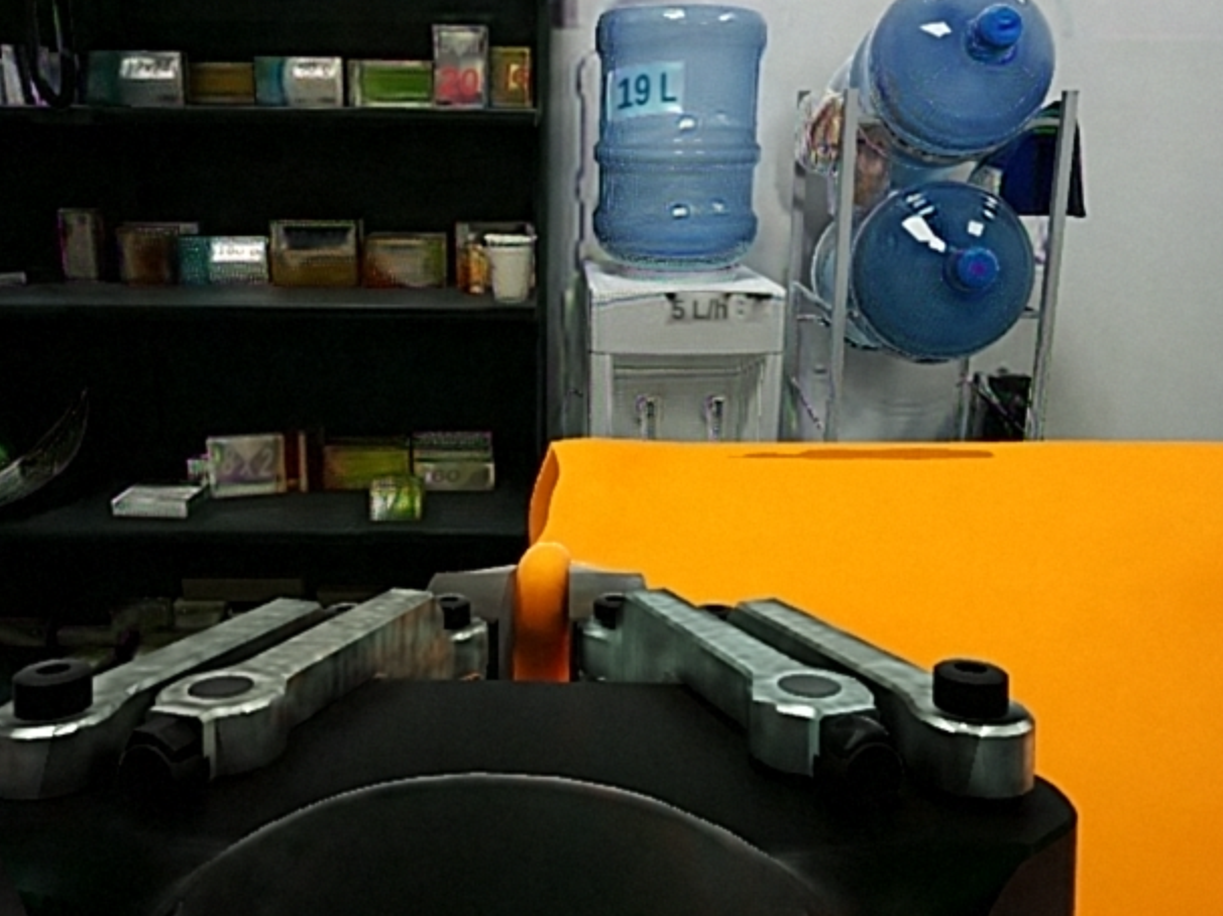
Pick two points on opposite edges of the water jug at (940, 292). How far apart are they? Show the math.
Physical span ≈ 27.7 cm
Edges: (940, 180), (940, 358)
Span in pixels = 358 − 180 = 178 px
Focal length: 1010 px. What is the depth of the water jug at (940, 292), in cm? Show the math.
Depth = focal length × physical span / span in pixels = 1010 × 27.7 / 178 = 157.2 cm
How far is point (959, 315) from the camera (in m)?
1.531
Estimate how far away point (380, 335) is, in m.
1.979
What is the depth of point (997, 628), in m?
0.217
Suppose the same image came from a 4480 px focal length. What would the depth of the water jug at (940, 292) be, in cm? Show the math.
Depth = focal length × physical span / span in pixels = 4480 × 27.7 / 178 = 697.2 cm
